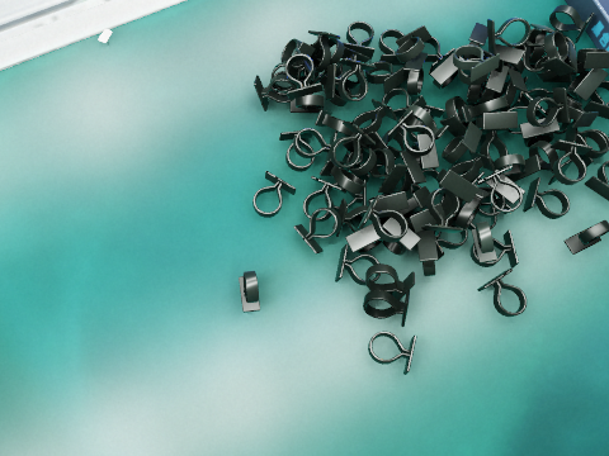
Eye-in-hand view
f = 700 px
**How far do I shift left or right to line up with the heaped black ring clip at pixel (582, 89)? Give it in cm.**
14.5 cm to the right

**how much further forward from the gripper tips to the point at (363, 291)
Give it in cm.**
16.2 cm

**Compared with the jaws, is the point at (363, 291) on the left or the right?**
right

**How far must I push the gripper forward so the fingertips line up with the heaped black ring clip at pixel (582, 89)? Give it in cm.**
22.8 cm

